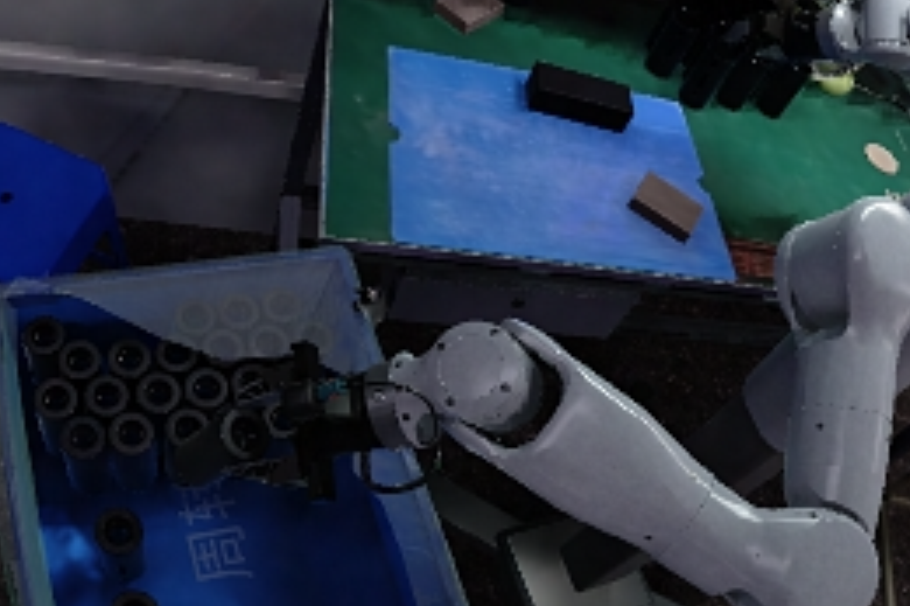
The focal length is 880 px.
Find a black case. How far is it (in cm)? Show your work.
Location: (572, 99)
Edges: (525, 83), (633, 110)
Size in the image = sqrt((633 - 525)**2 + (110 - 83)**2) = 111 px
Actual size ~ 16.4 cm
Depth = focal length * actual size / size in the image = 880 * 16.4 / 111 = 130.0 cm
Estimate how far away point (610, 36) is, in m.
1.458
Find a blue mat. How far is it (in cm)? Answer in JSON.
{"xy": [526, 180], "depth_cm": 118.6}
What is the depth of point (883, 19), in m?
0.993
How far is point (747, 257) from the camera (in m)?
1.256
